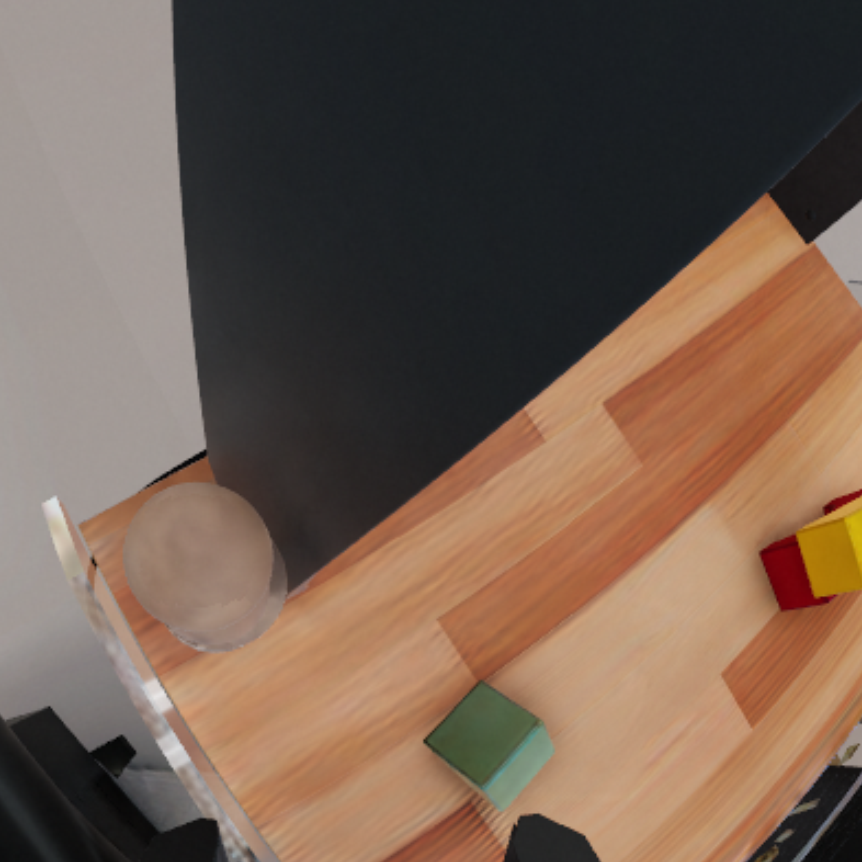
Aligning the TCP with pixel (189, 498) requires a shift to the left.
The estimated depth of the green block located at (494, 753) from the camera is 193 millimeters.
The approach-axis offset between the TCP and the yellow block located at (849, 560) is 105 millimeters.
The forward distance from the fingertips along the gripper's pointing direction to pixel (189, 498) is 10 millimeters.
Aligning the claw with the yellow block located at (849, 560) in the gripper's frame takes 174 millimeters to the right and 21 millimeters down.
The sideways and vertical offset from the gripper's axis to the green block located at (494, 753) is 41 millimeters to the right and 69 millimeters down.
